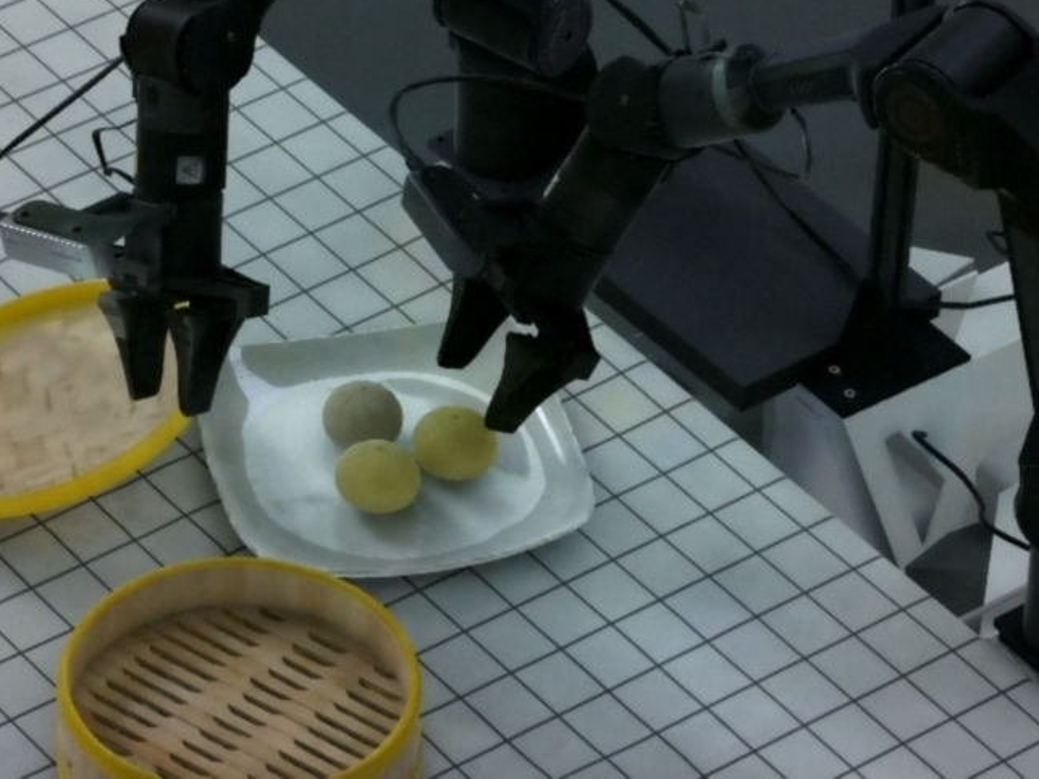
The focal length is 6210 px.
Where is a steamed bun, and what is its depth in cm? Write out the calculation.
Location: (370, 414)
Edges: (321, 418), (401, 407)
Size in the image = √((401 − 321)² + (418 − 407)²) = 81 px
Physical size ≈ 5.2 cm
Depth = focal length × physical size / size in the image = 6210 × 5.2 / 81 = 398.7 cm
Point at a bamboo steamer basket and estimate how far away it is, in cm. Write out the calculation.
Location: (343, 613)
Edges: (58, 668), (418, 668)
Size in the image = 418 − 58 = 360 px
Physical size ≈ 21.8 cm
Depth = focal length × physical size / size in the image = 6210 × 21.8 / 360 = 376.1 cm
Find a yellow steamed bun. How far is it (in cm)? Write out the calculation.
Location: (382, 485)
Edges: (334, 475), (419, 475)
Size in the image = 419 − 334 = 85 px
Physical size ≈ 5.4 cm
Depth = focal length × physical size / size in the image = 6210 × 5.4 / 85 = 394.5 cm
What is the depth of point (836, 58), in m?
3.727
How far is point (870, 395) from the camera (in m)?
4.082
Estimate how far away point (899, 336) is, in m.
4.088
